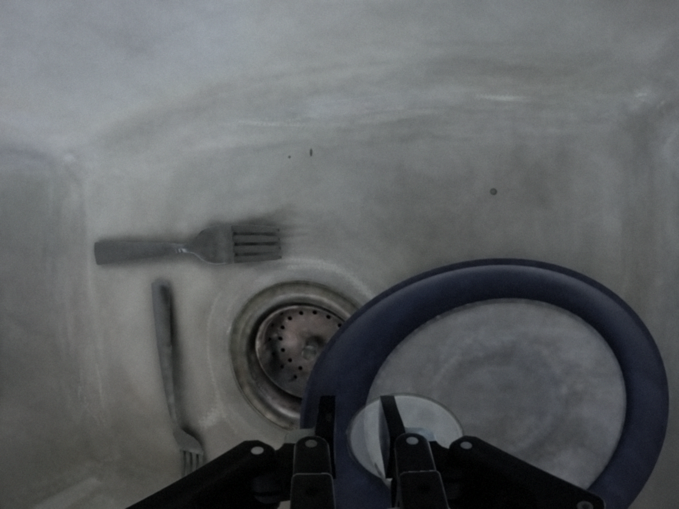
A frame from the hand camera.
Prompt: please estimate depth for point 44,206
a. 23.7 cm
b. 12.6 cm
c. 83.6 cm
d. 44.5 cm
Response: a

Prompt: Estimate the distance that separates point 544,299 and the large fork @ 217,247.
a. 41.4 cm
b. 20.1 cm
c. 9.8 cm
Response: b

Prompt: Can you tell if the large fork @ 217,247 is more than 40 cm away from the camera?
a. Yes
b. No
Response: b

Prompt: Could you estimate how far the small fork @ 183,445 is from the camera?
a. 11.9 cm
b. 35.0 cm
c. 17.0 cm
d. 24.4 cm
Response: d

